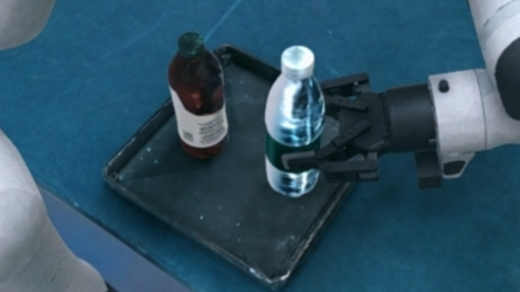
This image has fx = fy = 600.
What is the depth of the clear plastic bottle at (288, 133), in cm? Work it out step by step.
True size ≈ 6.2 cm
Edges: (266, 133), (321, 133)
Apparent size = 321 - 266 = 55 px
Depth = focal length * true size / apparent size = 600 * 6.2 / 55 = 67.6 cm
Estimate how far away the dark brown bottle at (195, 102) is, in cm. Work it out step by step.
True size ≈ 6.2 cm
Edges: (174, 106), (224, 99)
Apparent size = sqrt((224 - 174)^2 + (106 - 99)^2) = 50 px
Depth = focal length * true size / apparent size = 600 * 6.2 / 50 = 74.4 cm
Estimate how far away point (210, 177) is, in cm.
80.0
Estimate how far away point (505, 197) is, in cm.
77.1
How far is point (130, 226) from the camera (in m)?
0.763
